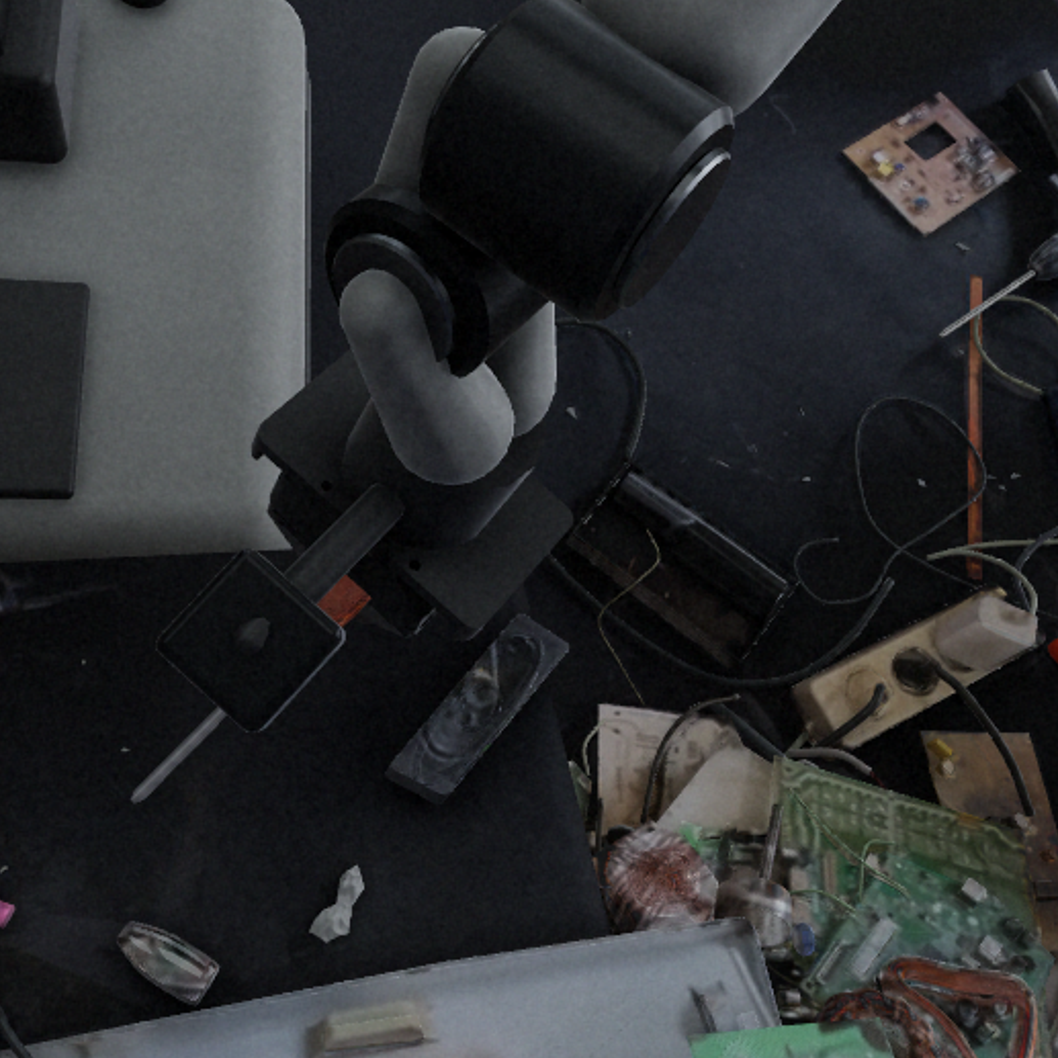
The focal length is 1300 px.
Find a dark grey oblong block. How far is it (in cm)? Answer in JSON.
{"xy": [529, 657], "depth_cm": 56.8}
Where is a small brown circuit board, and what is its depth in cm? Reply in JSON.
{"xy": [960, 166], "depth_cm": 128.9}
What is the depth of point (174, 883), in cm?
52.5
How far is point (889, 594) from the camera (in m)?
1.104
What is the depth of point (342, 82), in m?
1.194
